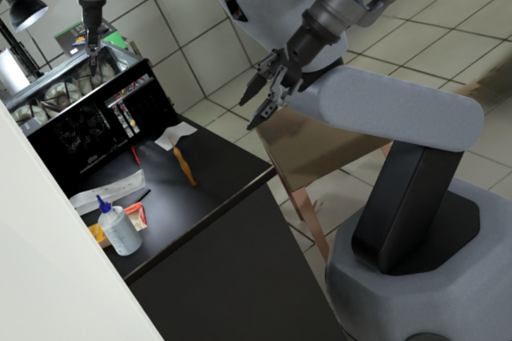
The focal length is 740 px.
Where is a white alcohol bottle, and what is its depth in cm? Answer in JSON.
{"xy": [115, 228], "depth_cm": 152.5}
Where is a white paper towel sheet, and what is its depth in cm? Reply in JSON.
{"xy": [175, 134], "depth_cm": 189.5}
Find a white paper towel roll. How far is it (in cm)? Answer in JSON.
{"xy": [3, 64], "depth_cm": 224.9}
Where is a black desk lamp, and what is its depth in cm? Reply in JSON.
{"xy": [34, 7], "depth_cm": 205.3}
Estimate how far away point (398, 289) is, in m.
1.82
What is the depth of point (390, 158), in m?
1.91
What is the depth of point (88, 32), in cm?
177.9
